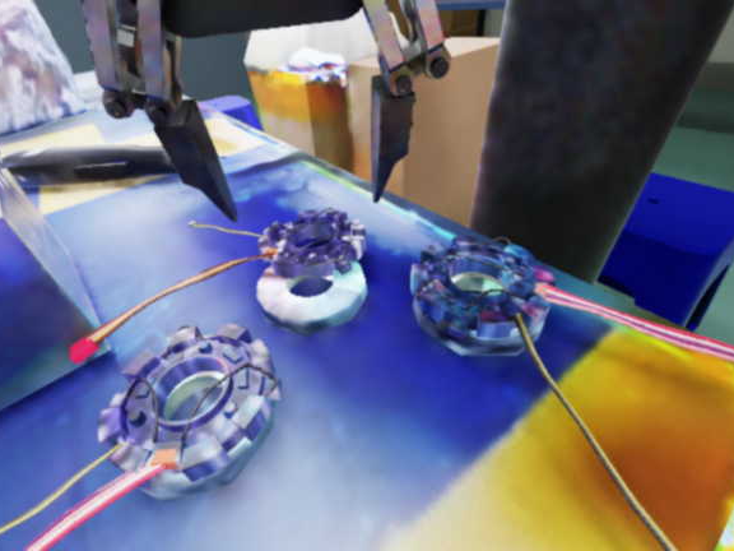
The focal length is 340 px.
**From where this photo was taken, how far away is the dark grey electric screwdriver seen at (79, 158)? Give it in cm. Number only.**
30.9

**How long would a straight line from pixel (597, 241) to pixel (549, 223) be? Give it in cm. Number only.**
4.5

**Tell me how far into the scene the faceted ring seen at (470, 337) sits, measured from the camera. Give it in cm. Number only.**
15.3

